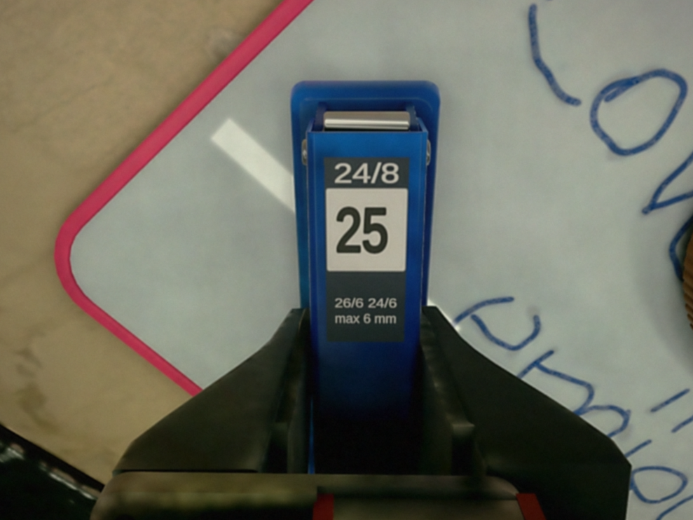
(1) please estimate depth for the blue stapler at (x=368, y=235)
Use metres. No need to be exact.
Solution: 0.13 m
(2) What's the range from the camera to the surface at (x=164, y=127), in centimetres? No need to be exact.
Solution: 20 cm
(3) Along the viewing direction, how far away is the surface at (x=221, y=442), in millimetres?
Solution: 103 mm
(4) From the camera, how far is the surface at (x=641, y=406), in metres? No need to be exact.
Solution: 0.26 m
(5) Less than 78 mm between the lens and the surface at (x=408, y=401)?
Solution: no
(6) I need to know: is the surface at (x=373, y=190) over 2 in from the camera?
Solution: yes
